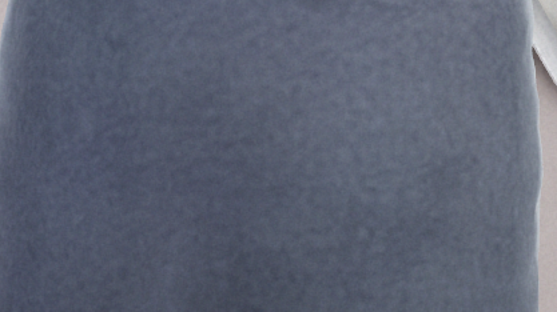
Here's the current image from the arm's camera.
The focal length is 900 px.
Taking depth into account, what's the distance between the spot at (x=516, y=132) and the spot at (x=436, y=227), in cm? Around 2.0 centimetres.
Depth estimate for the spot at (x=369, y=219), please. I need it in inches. Depth: 4.6 inches.
